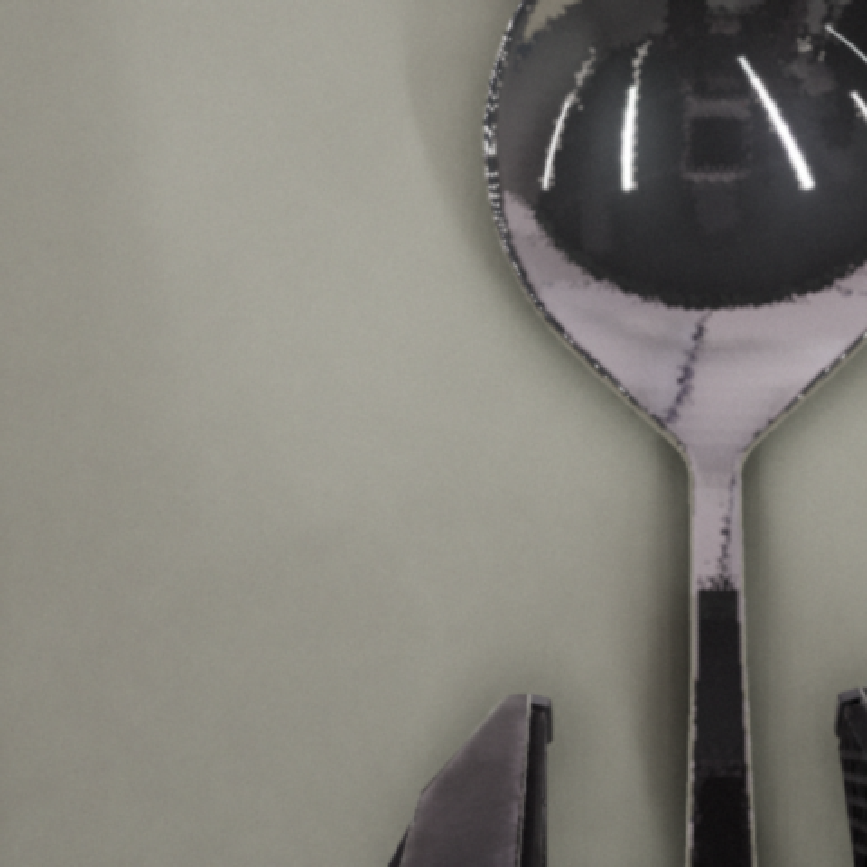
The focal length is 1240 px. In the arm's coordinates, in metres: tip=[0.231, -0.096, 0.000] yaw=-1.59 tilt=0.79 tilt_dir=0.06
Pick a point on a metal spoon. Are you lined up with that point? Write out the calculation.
Metal spoon: at (678, 168)
Where the gripper would land, going straight down: (678, 743)
Offset right in the picture ≈ 0.001 m
Offset up in the picture ≈ 0.057 m
Picture right, in the arm's axes = (cos(yaw), sin(yaw)) = (cos(-1.59), sin(-1.59)) = (-0.019, -1.000)
Picture up, in the arm's axes = (-sin(yaw), cos(yaw)) = (1.000, -0.019)
Move = offset right × picture right + offset up × picture up = 0.001 × (-0.019, -1.000) + 0.057 × (1.000, -0.019) = (0.057, -0.002) m
Goal = tip + move = (0.231, -0.096) + (0.057, -0.002) = (0.288, -0.098) m
Distance to move = √(0.057² + (-0.002)²) = 0.057 m
Lined up (within 0.02 m)? 0.057 ≥ 0.02, so no
